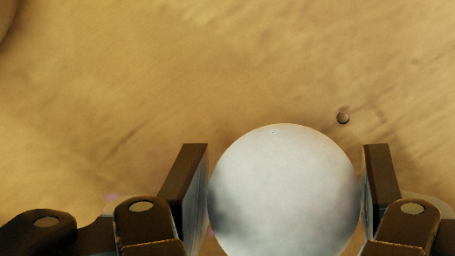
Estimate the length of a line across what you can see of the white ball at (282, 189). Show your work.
Actual span ≈ 3.8 cm
Edge pixels: (208, 189), (359, 189)
Apparent span = 359 - 208 = 151 px
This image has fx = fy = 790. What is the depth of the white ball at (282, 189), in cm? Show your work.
Distance from the camera = focal length × actual span / apparent span = 790 × 3.8 / 151 = 19.9 cm
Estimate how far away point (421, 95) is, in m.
0.246
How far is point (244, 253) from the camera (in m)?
0.192
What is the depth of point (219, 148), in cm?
25.1
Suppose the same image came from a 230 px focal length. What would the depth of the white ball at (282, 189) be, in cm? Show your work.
Distance from the camera = focal length × actual span / apparent span = 230 × 3.8 / 151 = 5.8 cm
